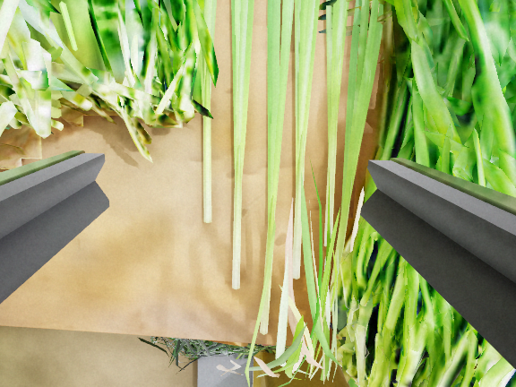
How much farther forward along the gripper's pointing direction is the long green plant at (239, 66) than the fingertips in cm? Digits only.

10.3

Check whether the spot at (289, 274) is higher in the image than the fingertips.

no

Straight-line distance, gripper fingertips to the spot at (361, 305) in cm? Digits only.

14.0

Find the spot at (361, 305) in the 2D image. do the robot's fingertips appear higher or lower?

higher

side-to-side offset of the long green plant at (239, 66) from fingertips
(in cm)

0.2 to the right

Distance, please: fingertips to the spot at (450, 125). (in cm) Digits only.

11.6

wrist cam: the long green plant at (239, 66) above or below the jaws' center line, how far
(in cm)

4.8 up

